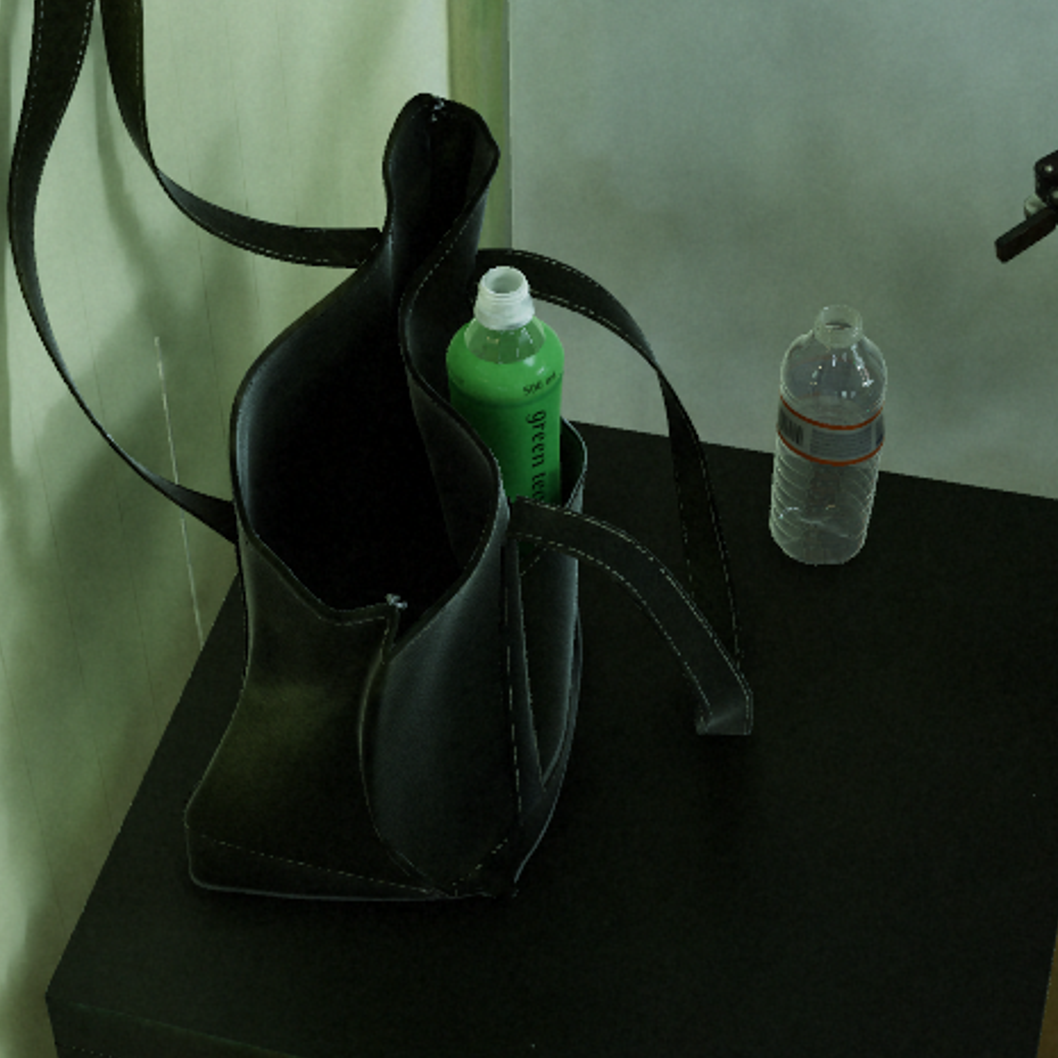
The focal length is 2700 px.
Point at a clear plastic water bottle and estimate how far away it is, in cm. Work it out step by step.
Location: (849, 369)
Edges: (778, 430), (884, 438)
Apparent span = sqrt((884 - 778)**2 + (438 - 430)**2) = 106 px
Actual span ~ 6.5 cm
Depth = focal length * actual span / apparent span = 2700 * 6.5 / 106 = 165.6 cm
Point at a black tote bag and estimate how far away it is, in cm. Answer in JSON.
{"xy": [353, 742], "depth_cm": 147.2}
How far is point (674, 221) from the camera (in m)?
2.242
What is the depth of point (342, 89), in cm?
195.9
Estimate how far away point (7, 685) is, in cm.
154.5
